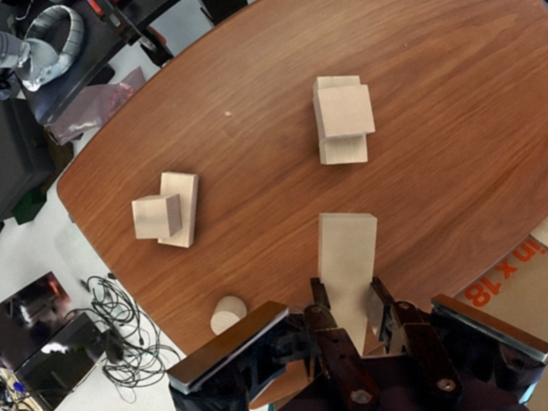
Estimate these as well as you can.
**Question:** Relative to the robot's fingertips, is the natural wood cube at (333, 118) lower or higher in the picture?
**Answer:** Higher.

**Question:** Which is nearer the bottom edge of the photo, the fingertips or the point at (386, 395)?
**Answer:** The point at (386, 395).

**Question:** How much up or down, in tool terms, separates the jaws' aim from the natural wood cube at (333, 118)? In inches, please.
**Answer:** Up by 3.9 inches.

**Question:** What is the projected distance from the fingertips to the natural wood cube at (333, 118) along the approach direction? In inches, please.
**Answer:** 0.5 inches.

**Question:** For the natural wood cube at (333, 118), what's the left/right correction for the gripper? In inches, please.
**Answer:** Left by 0.3 inches.

